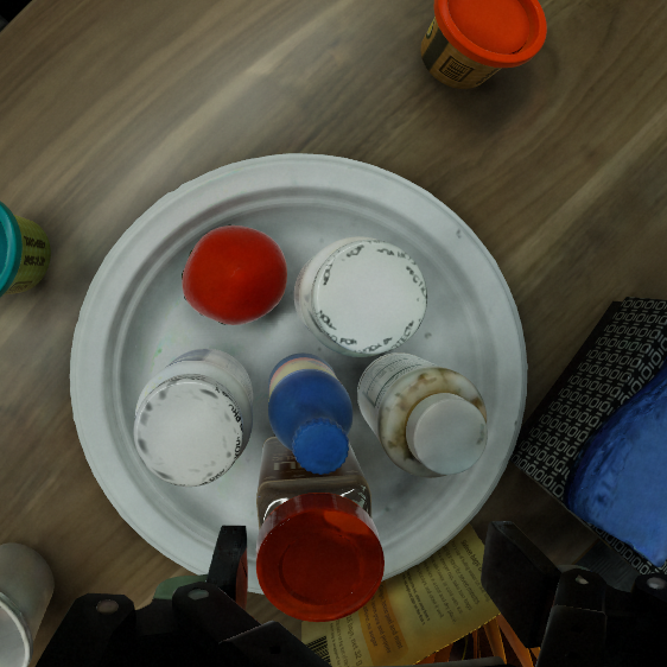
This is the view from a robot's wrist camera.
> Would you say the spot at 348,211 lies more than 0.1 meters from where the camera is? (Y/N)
Y
